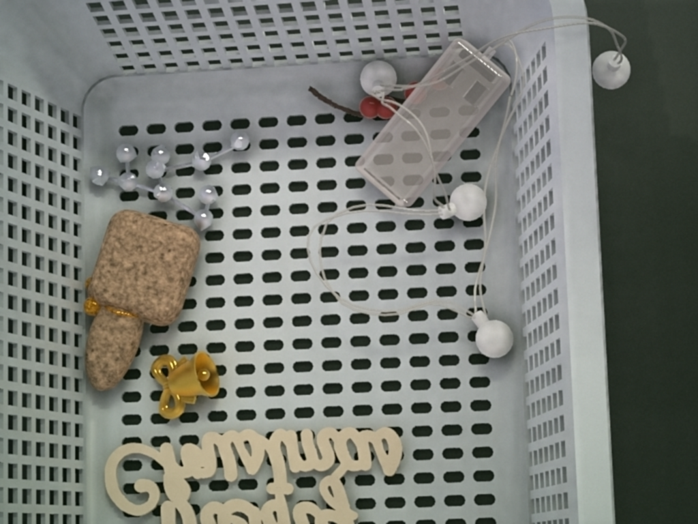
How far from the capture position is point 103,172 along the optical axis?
854mm

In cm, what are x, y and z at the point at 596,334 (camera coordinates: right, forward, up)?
(9.7, 72.3, -2.9)

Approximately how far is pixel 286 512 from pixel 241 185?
6.05 inches

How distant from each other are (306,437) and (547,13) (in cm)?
22.1

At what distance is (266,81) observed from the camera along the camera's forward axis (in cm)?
86.2

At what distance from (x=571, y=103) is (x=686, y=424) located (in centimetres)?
16.8

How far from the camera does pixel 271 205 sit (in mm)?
855

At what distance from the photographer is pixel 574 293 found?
726mm

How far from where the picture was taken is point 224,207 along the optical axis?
0.86 meters

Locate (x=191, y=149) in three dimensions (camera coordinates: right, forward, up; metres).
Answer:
(-0.074, 0.866, 0.053)

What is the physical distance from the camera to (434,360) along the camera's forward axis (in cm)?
83.3

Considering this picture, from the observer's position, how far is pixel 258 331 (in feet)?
2.77

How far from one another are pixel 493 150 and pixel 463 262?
0.05m

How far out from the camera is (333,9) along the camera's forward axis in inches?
31.82
